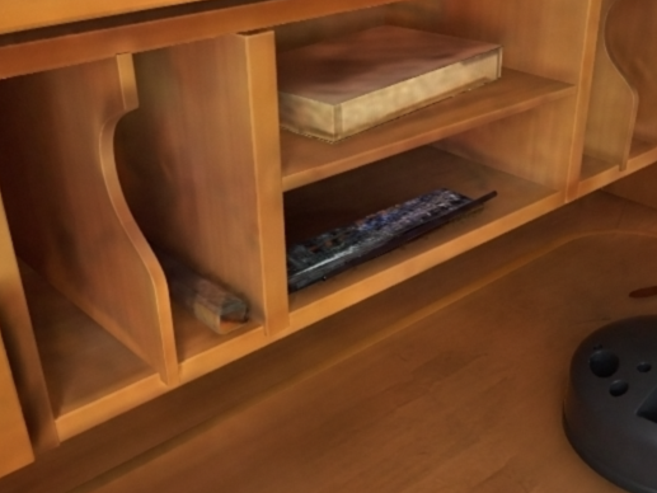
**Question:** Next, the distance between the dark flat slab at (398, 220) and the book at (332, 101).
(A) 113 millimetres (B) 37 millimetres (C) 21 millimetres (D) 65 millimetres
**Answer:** A

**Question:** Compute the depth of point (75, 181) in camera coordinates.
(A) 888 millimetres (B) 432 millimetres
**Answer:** B

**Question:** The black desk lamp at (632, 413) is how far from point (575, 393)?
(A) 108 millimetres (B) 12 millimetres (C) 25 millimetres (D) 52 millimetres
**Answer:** D

